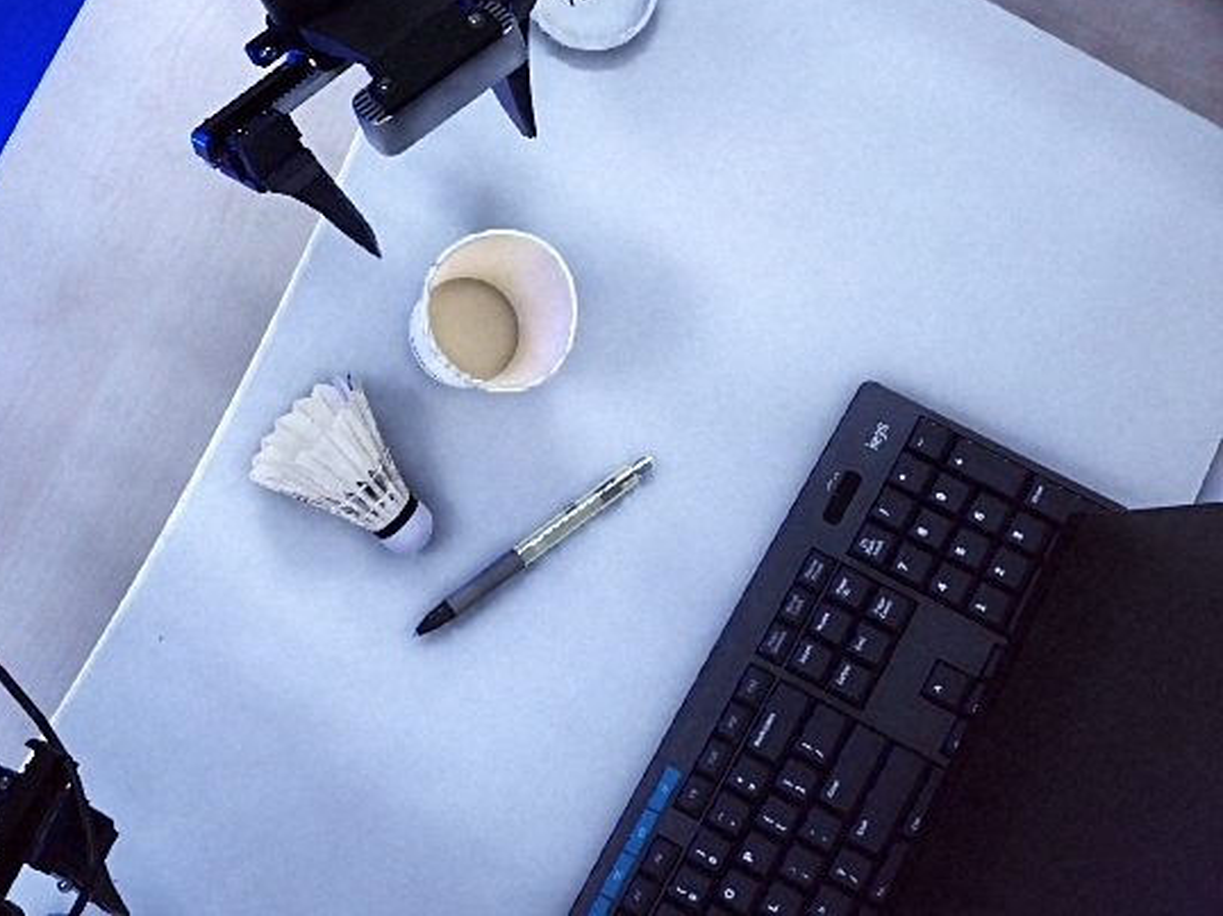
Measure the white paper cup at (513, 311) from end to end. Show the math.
Actual size ≈ 7.5 cm
Edges: (413, 311), (576, 311)
Size in pixels = 576 - 413 = 163 px
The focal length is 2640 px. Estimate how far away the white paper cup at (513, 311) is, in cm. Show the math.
Distance from the camera = focal length * actual size / size in pixels = 2640 * 7.5 / 163 = 121.5 cm
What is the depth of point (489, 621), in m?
1.221
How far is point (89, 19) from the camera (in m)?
1.291
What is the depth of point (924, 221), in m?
1.279
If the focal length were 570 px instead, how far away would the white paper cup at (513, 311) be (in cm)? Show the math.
Distance from the camera = focal length * actual size / size in pixels = 570 * 7.5 / 163 = 26.2 cm
